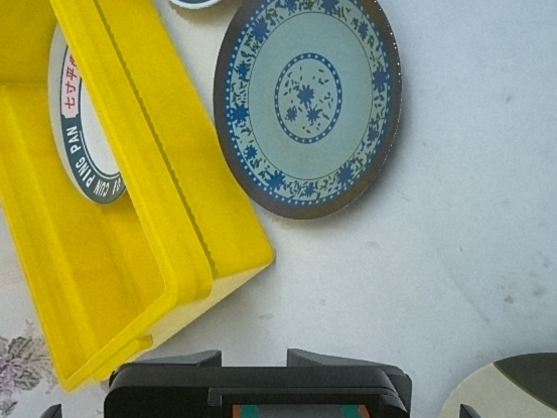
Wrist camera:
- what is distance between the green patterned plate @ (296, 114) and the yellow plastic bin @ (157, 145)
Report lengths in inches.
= 3.9
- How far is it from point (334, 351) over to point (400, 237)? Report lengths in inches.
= 3.9
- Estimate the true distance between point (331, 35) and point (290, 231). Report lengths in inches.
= 5.2
